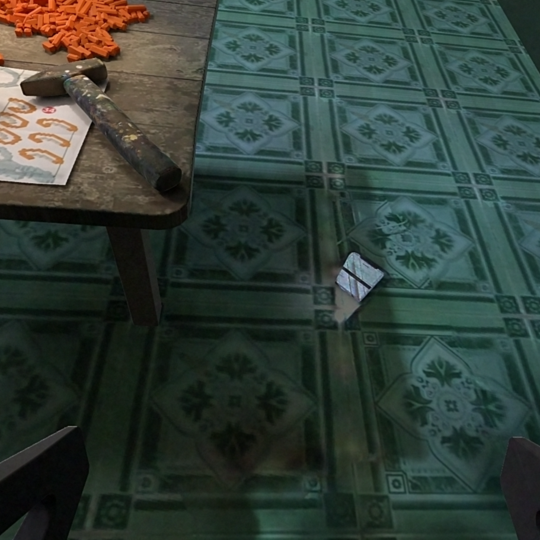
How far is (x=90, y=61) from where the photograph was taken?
51.1cm

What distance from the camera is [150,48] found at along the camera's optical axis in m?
0.585

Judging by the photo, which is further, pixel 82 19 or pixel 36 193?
pixel 82 19

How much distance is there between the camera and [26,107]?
0.485 metres

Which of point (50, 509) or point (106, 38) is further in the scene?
point (106, 38)

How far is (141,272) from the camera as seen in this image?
589 mm

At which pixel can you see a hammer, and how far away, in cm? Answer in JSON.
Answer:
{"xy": [140, 145], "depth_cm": 43.5}

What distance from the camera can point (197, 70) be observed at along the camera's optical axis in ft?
1.860

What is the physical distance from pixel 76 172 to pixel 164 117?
0.124 m

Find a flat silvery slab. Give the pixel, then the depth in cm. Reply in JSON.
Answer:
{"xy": [355, 271], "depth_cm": 81.1}

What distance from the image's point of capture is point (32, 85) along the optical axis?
1.575ft

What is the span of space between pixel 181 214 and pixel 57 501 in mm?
354

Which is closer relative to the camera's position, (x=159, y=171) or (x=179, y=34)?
(x=159, y=171)

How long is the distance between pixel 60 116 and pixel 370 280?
55.1 centimetres

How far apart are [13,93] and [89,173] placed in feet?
0.518

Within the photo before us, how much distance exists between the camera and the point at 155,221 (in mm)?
423

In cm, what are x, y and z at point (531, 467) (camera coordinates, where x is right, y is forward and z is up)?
(5.3, 9.0, -4.0)

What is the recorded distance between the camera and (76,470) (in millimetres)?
103

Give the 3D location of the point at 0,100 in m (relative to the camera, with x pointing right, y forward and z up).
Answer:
(-0.295, 0.487, 0.186)
